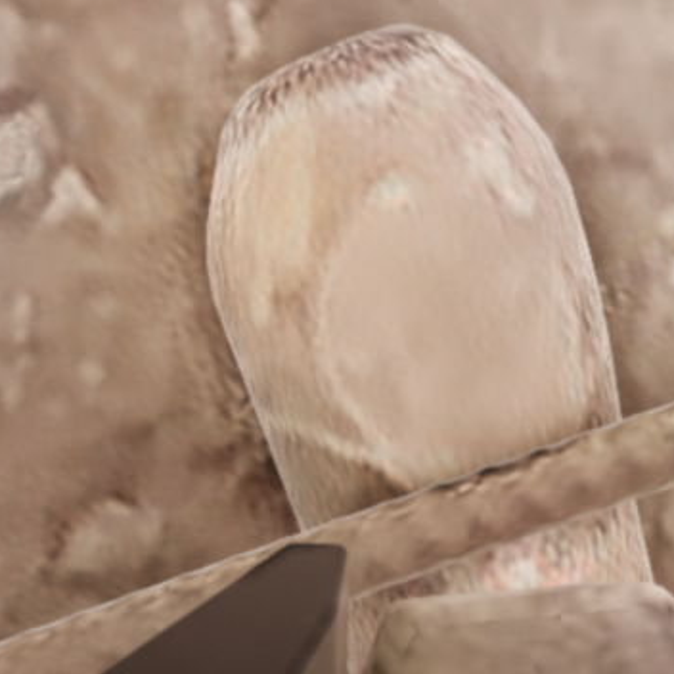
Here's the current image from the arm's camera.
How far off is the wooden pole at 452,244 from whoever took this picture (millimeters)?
206 mm
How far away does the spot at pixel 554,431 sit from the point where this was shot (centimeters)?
21.1 cm
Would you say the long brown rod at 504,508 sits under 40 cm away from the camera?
yes
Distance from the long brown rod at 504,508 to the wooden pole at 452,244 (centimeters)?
3.4 cm
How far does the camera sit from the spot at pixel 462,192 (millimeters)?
207 mm
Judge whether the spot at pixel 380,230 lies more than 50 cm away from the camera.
no
